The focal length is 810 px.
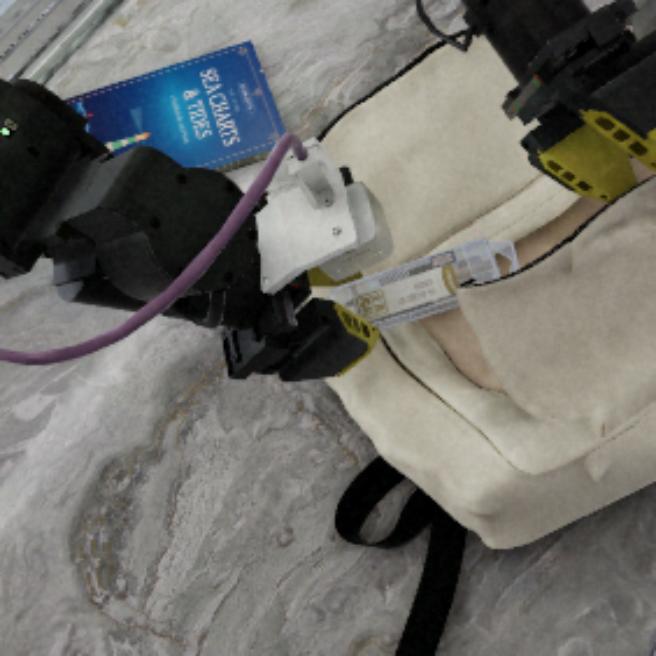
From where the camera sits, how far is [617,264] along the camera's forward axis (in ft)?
1.632

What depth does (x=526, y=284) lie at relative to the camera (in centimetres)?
48.7

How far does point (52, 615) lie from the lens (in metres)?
0.580

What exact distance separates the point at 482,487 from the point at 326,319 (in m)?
0.144

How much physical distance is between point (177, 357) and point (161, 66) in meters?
0.321

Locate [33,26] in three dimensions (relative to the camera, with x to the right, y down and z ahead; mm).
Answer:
(-308, -318, 865)

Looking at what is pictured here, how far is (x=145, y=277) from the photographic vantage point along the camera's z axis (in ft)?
1.221

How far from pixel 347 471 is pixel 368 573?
0.244ft

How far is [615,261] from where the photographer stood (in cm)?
49.6

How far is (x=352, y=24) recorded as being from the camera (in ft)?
2.607

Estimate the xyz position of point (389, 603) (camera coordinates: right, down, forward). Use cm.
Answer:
(4.3, 18.7, 54.9)

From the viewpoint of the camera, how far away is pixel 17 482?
628 mm

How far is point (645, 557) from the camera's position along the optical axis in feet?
1.761

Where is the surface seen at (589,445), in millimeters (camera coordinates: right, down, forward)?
(159, 71, 480)

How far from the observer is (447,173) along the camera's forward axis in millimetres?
642

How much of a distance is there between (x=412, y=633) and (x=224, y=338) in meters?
0.231
